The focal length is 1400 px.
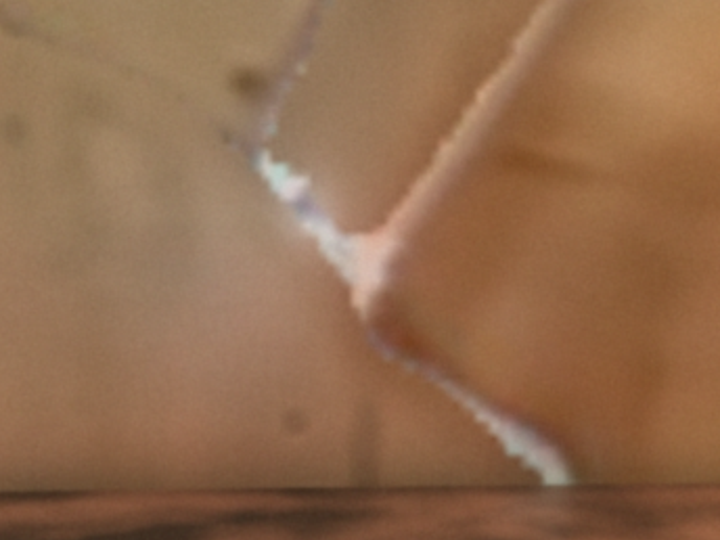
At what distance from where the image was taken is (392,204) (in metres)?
0.09

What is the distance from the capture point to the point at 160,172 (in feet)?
0.30

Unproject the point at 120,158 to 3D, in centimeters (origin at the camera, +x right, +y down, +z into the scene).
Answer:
(-1.6, -0.7, 9.1)

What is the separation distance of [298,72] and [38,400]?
28mm

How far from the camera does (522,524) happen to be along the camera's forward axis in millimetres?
87

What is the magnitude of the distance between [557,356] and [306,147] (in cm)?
2.2

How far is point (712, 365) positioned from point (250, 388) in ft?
0.10

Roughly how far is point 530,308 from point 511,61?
16mm

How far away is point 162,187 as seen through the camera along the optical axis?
0.09 m

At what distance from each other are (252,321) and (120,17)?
21 millimetres

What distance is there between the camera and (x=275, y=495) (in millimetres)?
93

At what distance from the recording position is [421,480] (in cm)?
9.5

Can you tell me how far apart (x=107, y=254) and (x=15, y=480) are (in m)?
0.02

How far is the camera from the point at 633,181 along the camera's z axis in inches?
3.64

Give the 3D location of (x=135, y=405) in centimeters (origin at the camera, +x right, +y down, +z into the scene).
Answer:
(-1.5, 0.9, 9.3)

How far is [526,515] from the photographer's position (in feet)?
0.29

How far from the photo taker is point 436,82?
0.298ft

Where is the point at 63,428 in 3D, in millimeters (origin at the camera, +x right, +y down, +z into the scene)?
(-20, 11, 93)
